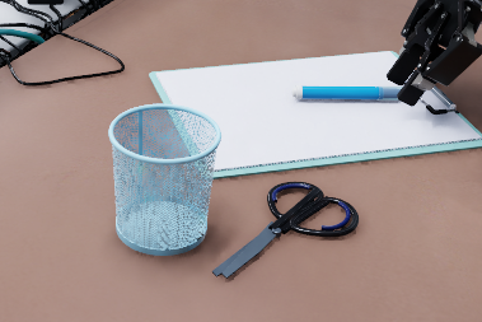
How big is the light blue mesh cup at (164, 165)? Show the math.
True size ≈ 13.0 cm
Edge pixels: (164, 104), (164, 255)
Size in pixels = 255 - 104 = 151 px
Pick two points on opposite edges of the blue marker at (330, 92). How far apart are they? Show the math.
True size ≈ 9.7 cm
Edge pixels: (291, 92), (378, 92)
Size in pixels = 378 - 291 = 87 px
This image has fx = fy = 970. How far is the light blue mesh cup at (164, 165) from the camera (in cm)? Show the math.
Depth = focal length · true size / size in pixels = 970 · 13.0 / 151 = 83.5 cm
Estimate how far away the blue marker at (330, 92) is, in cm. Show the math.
Depth = focal length · true size / size in pixels = 970 · 9.7 / 87 = 108.1 cm
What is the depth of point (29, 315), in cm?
75.6
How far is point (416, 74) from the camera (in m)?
1.02
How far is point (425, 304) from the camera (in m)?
0.78
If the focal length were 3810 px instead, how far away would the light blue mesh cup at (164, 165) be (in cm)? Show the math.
Depth = focal length · true size / size in pixels = 3810 · 13.0 / 151 = 328.0 cm
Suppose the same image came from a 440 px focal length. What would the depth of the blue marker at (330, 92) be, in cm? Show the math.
Depth = focal length · true size / size in pixels = 440 · 9.7 / 87 = 49.1 cm
